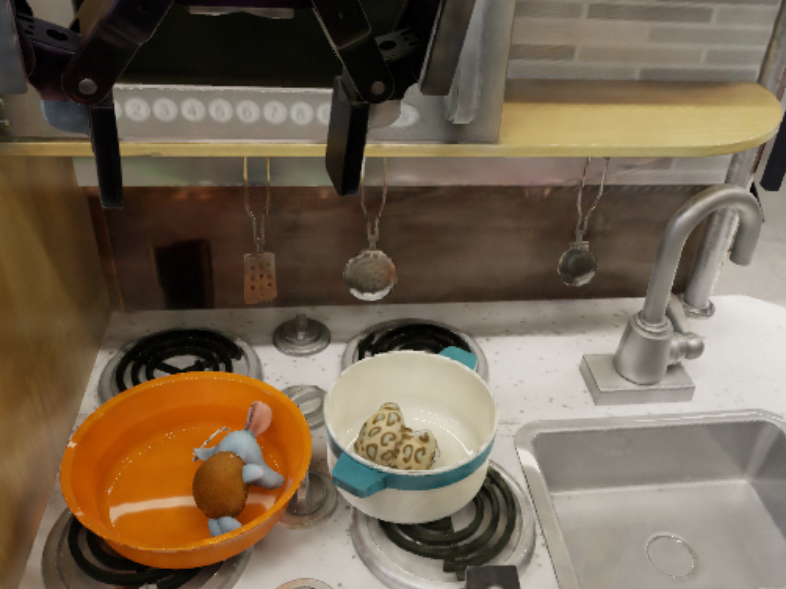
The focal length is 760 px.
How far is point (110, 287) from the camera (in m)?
0.709
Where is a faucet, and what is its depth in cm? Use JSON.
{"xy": [664, 376], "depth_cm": 67.7}
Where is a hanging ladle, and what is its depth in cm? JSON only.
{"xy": [572, 260], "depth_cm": 70.5}
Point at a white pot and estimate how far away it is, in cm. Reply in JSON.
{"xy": [434, 387], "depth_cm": 59.7}
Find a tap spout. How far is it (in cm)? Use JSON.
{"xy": [750, 218], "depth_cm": 61.9}
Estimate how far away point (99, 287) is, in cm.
68.3
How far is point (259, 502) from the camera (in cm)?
52.7
